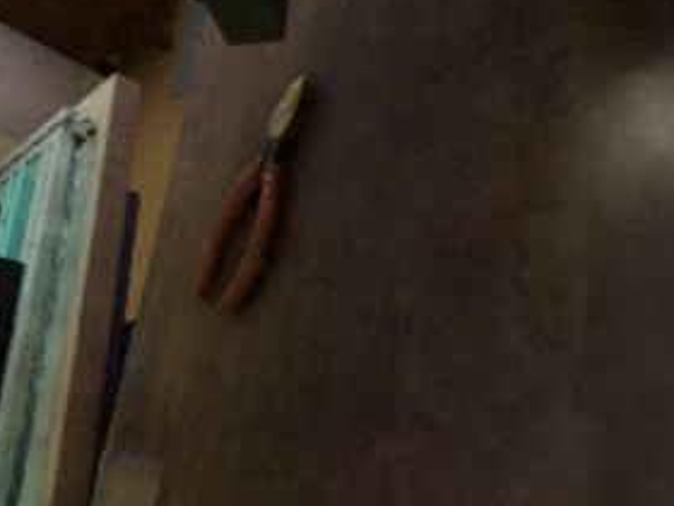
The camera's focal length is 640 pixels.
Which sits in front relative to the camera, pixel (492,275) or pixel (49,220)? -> Pixel (492,275).
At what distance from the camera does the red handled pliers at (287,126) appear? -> 337 mm.
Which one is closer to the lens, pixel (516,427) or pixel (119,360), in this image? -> Pixel (516,427).
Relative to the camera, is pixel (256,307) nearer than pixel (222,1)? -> No.
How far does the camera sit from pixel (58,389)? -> 571 mm.
